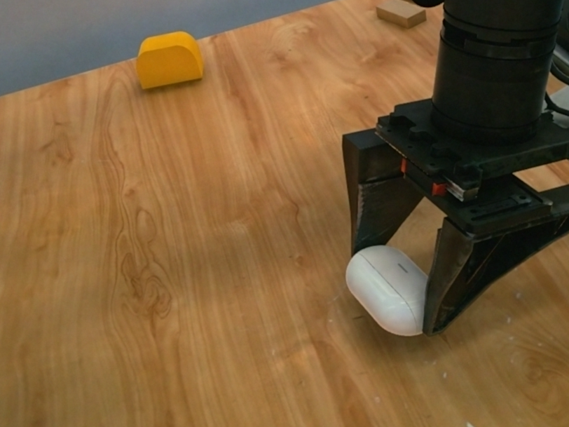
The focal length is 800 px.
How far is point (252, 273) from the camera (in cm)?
54.7
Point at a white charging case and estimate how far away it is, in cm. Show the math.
Position in the image: (396, 287)
Edges: (369, 313), (416, 265)
Apparent size = √((416 − 369)² + (313 − 265)²) = 67 px
True size ≈ 3.9 cm
Depth = focal length × true size ÷ apparent size = 800 × 3.9 ÷ 67 = 46.6 cm
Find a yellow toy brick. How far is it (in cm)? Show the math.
Position in the image: (157, 69)
Edges: (136, 66), (200, 53)
Apparent size = √((200 − 136)² + (66 − 53)²) = 65 px
True size ≈ 6.6 cm
Depth = focal length × true size ÷ apparent size = 800 × 6.6 ÷ 65 = 81.2 cm
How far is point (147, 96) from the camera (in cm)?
79.1
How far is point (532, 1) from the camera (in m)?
0.366
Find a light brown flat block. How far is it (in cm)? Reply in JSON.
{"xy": [403, 11], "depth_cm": 80.8}
